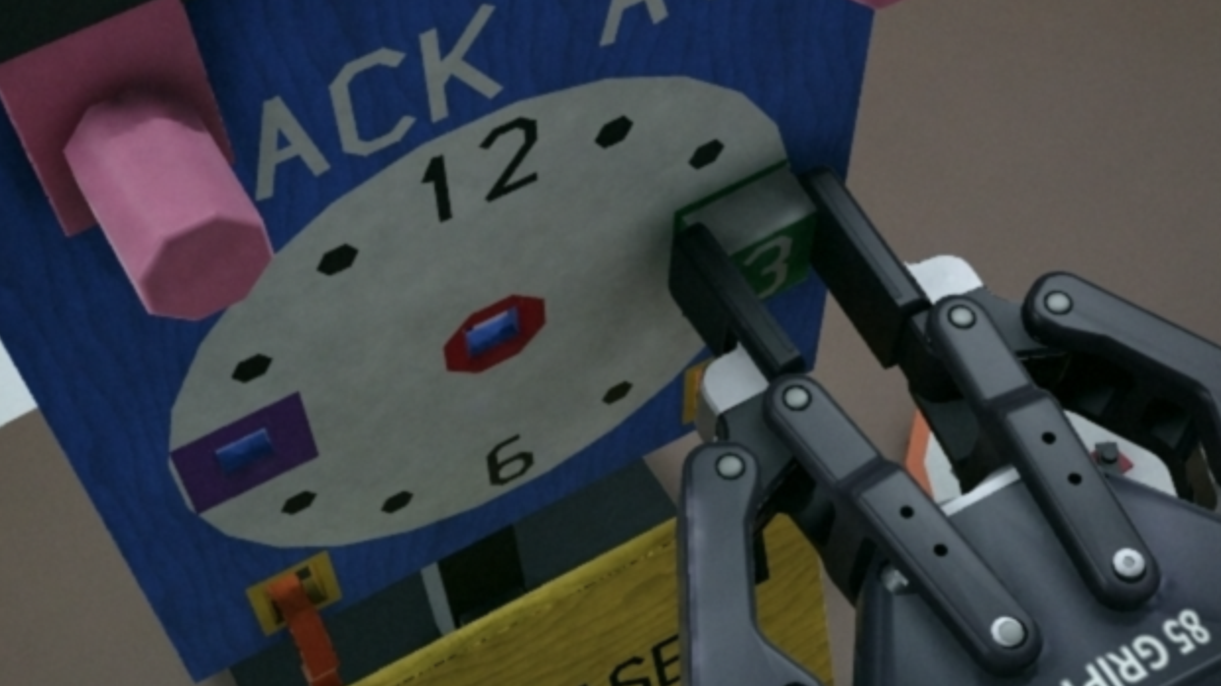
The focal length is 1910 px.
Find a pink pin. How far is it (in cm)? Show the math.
Position in the image: (166, 195)
Edge pixels: (112, 96), (227, 306)
Apparent size = √((227 − 112)² + (306 − 96)²) = 239 px
Physical size ≈ 3.1 cm
Distance = focal length × physical size / apparent size = 1910 × 3.1 / 239 = 24.8 cm
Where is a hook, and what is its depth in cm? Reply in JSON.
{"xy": [290, 588], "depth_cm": 42.2}
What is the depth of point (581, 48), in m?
0.312
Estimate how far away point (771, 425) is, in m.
0.343
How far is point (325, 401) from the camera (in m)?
0.359
